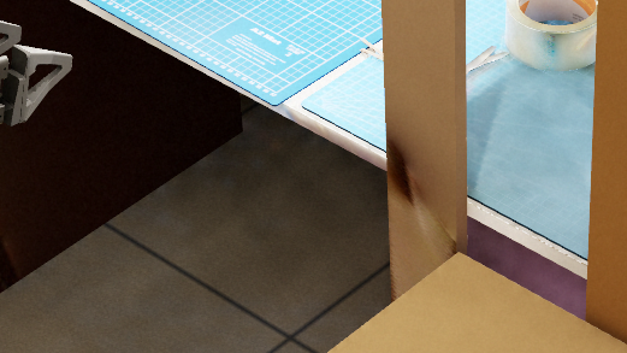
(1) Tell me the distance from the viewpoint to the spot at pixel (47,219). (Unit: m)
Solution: 3.08
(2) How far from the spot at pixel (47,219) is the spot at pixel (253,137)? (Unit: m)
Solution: 0.38
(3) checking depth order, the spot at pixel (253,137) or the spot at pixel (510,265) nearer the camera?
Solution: spot at pixel (510,265)
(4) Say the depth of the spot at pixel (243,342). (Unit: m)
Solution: 2.97
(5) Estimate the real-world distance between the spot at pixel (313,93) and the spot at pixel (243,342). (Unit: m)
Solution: 0.88
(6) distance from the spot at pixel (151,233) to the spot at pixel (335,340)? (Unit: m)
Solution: 0.35
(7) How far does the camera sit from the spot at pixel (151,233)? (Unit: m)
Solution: 3.16
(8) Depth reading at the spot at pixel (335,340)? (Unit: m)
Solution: 2.96
